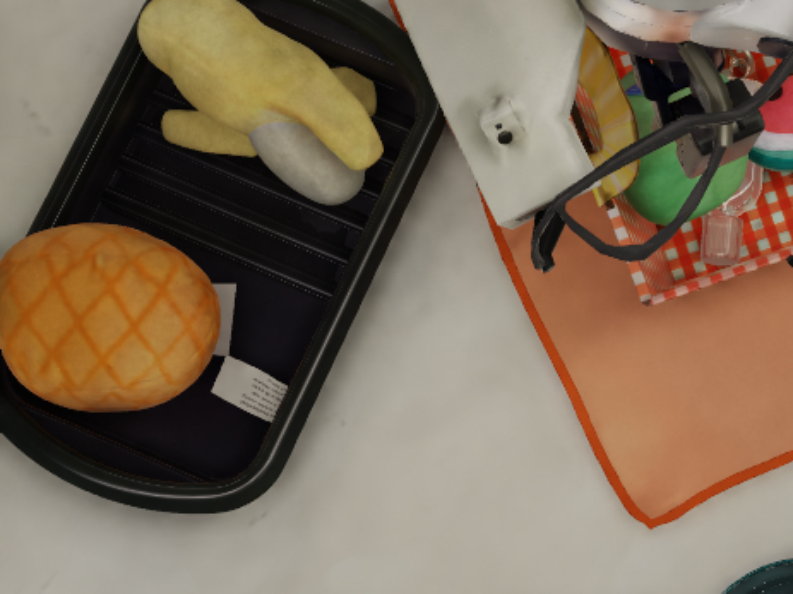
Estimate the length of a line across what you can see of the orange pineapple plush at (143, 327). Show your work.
True size: about 7.7 cm
Endpoints: (139, 408), (149, 234)
Size in the image = sqrt((149 - 139)^2 + (408 - 234)^2) = 174 px
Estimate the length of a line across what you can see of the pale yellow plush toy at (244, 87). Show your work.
True size: about 12.2 cm
Endpoints: (140, 45), (381, 144)
Size in the image = sqrt((381 - 140)^2 + (144 - 45)^2) = 261 px
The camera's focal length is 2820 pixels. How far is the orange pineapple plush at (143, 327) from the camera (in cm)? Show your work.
Distance from the camera = focal length * true size / size in the image = 2820 * 7.7 / 174 = 124.8 cm
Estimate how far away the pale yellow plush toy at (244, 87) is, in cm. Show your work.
Distance from the camera = focal length * true size / size in the image = 2820 * 12.2 / 261 = 131.8 cm
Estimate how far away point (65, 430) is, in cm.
127.3
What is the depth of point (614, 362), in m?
1.308
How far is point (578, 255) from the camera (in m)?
1.322
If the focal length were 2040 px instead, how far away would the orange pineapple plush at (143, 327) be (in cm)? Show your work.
Distance from the camera = focal length * true size / size in the image = 2040 * 7.7 / 174 = 90.3 cm
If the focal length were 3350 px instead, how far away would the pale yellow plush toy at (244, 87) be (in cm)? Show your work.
Distance from the camera = focal length * true size / size in the image = 3350 * 12.2 / 261 = 156.6 cm
